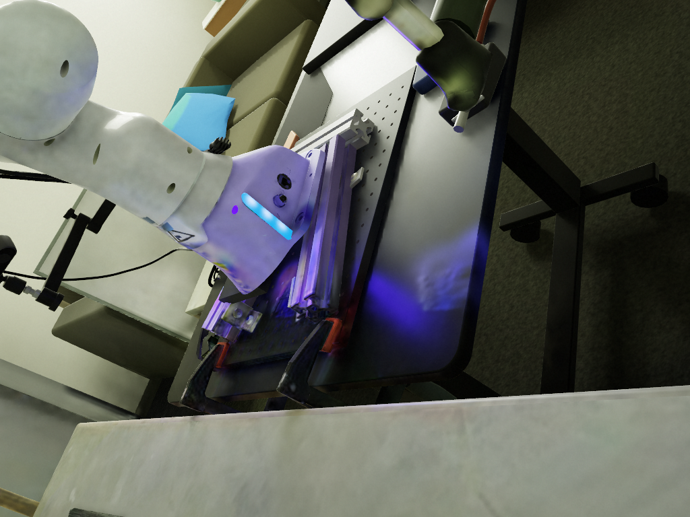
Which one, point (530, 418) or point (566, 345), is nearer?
point (530, 418)

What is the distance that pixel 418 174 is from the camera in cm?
72.7

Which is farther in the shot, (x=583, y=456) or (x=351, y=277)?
(x=351, y=277)

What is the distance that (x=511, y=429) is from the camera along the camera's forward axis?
1.359 feet

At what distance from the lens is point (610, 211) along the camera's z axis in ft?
4.673

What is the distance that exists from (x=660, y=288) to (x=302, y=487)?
97.9 cm

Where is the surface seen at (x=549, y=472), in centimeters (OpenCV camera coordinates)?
(13.1, 13.8, 37.6)

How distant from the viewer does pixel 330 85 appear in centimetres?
114.4

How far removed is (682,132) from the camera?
1381 mm

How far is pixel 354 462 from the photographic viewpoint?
1.697 feet

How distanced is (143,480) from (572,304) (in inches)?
35.31

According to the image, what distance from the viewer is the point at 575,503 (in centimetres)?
35.4

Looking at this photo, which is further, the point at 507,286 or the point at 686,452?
the point at 507,286

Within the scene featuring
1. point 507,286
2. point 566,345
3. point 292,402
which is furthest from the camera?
point 292,402

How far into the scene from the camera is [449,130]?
2.382ft

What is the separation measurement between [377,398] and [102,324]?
5.671 ft

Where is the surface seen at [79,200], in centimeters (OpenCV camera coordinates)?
(-93.1, -20.5, 206.0)

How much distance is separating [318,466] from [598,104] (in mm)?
1464

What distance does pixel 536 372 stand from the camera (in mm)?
1346

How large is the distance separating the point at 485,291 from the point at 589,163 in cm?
43.4

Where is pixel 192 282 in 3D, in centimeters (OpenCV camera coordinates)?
(-57.2, 9.0, 220.0)

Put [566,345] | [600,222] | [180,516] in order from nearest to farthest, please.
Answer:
1. [180,516]
2. [566,345]
3. [600,222]

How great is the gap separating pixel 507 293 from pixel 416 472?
1145mm
